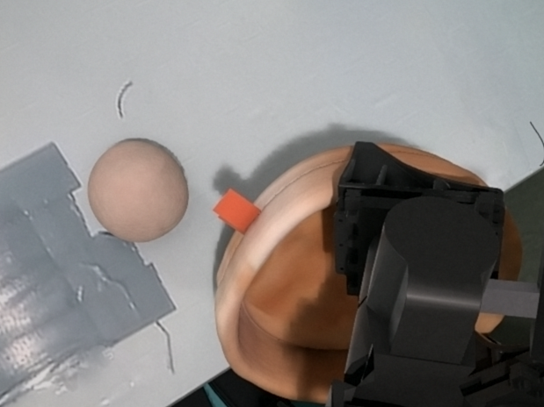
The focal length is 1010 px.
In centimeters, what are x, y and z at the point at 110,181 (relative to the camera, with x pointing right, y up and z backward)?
(-13.4, 1.9, -83.6)

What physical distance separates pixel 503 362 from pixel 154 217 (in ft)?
1.014

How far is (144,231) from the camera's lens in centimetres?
84.8

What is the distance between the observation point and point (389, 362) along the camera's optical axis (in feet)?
1.608

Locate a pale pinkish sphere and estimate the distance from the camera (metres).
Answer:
[127, 200], 0.832 metres

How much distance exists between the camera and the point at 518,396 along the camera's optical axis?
690 mm

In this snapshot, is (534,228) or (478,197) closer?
(478,197)

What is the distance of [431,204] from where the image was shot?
507 millimetres

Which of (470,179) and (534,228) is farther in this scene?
(534,228)

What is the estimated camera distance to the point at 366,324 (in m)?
0.543

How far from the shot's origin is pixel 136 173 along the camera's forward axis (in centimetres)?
83.4

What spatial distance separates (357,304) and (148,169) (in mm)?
207

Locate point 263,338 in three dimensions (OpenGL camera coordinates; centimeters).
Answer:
(-0.7, -10.6, -79.5)

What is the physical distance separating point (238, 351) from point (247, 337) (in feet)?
0.099

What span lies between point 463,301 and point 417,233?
0.043 m

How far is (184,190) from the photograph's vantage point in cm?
86.0

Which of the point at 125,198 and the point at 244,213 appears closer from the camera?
the point at 244,213

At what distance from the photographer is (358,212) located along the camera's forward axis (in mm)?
599
